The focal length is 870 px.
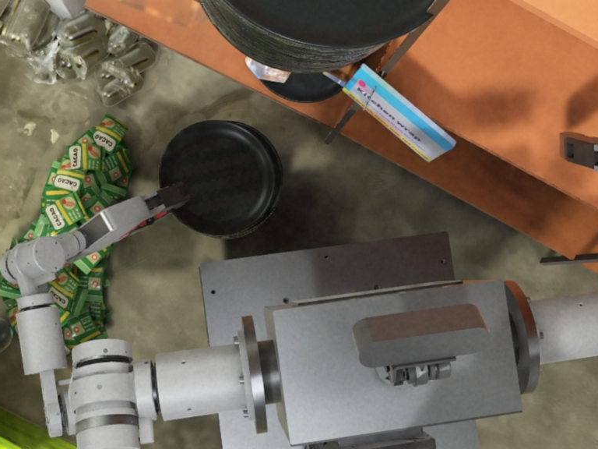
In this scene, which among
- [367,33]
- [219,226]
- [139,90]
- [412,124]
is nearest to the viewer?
[367,33]

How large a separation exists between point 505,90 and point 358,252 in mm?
441

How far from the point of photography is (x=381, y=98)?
1.46 metres

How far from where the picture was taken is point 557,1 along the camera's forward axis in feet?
3.22

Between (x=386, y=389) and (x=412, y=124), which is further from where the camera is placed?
(x=412, y=124)

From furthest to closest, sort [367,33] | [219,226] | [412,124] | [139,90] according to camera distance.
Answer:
[139,90] > [219,226] > [412,124] > [367,33]

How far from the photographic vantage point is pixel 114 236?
1711 millimetres

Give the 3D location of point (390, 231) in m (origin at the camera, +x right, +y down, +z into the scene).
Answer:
(0.230, 0.017, 2.195)

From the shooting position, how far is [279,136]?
2185mm

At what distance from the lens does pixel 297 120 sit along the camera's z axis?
7.193 feet

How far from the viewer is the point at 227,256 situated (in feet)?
7.06

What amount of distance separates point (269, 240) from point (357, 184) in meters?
0.26

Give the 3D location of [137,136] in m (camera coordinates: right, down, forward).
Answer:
(-0.401, -0.217, 2.151)

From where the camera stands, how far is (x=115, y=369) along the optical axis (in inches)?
47.13

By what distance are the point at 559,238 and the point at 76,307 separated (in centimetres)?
113.0

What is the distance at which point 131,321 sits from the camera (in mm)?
2117

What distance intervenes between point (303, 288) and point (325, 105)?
0.47 m

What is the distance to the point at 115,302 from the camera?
211.6cm

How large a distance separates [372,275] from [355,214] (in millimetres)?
437

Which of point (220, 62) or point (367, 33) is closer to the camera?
point (367, 33)

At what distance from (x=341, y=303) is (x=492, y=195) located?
3.106ft

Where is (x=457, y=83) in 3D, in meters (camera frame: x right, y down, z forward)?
(0.281, -0.251, 1.550)
